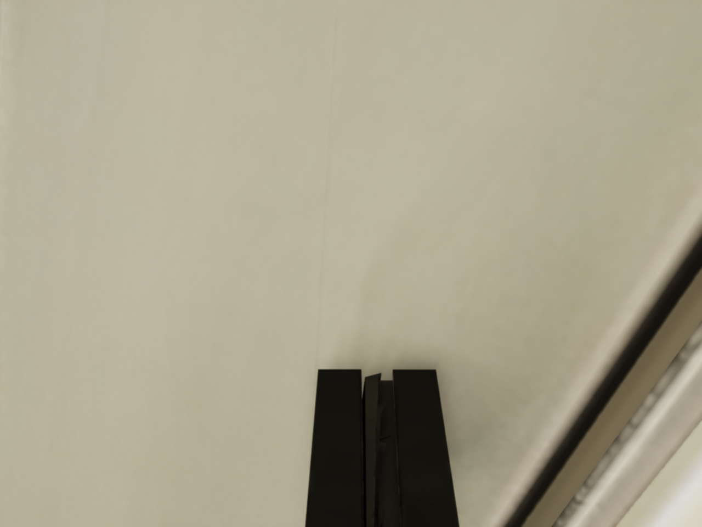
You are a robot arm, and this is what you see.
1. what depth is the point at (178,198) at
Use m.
About 0.128 m.
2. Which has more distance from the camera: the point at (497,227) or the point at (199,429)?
the point at (199,429)
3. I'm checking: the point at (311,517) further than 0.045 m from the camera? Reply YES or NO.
YES
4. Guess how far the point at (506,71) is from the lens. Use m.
About 0.100 m.
